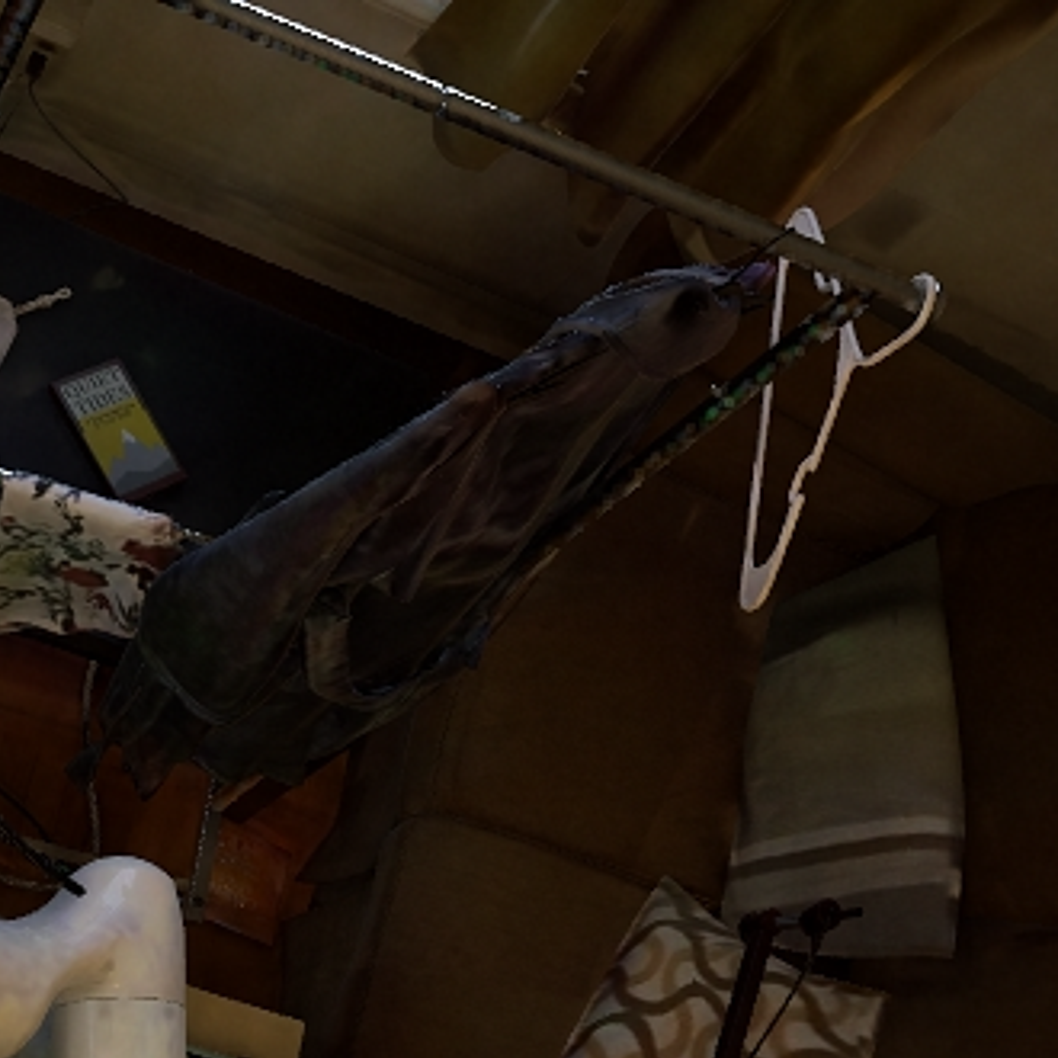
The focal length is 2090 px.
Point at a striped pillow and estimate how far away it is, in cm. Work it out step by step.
Position in the image: (835, 831)
Edge pixels: (744, 732), (961, 754)
Span in the image = sqrt((961 - 744)^2 + (754 - 732)^2) = 218 px
Physical span: about 29.8 cm
Depth = focal length * physical span / span in the image = 2090 * 29.8 / 218 = 285.7 cm
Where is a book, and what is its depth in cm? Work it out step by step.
Position in the image: (107, 434)
Edge pixels: (81, 372), (153, 496)
Span in the image = sqrt((153 - 81)^2 + (496 - 372)^2) = 143 px
Physical span: about 18.7 cm
Depth = focal length * physical span / span in the image = 2090 * 18.7 / 143 = 273.3 cm
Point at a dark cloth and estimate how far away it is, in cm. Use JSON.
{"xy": [264, 694], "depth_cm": 219.6}
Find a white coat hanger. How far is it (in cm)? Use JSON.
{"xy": [751, 581], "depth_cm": 177.1}
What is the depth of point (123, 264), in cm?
278.9
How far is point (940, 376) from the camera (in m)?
2.967
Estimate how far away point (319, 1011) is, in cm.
285.9
